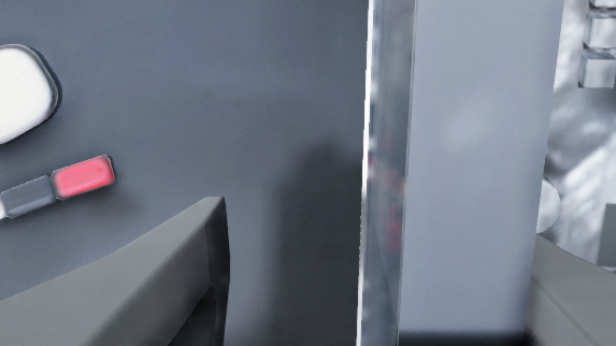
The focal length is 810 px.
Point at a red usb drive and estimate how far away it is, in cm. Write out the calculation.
Position in the image: (67, 186)
Endpoints: (52, 173), (61, 199)
Apparent size = √((61 − 52)² + (199 − 173)²) = 28 px
True size ≈ 1.7 cm
Depth = focal length × true size ÷ apparent size = 810 × 1.7 ÷ 28 = 49.2 cm
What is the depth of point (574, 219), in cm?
26.1
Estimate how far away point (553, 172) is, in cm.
25.5
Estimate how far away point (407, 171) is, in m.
0.076
